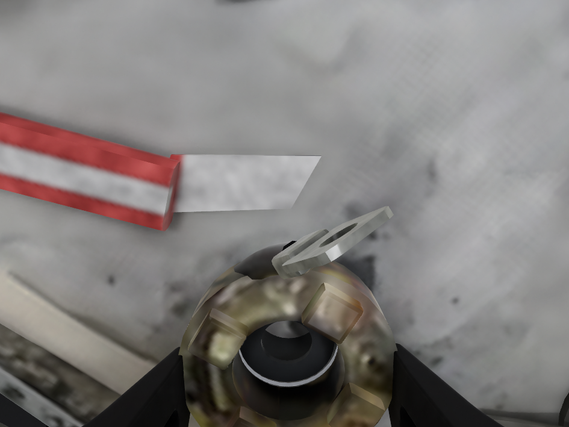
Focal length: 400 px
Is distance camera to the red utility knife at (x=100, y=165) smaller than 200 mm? Yes.
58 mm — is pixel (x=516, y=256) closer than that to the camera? No.
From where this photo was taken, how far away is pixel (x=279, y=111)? Around 107 mm.
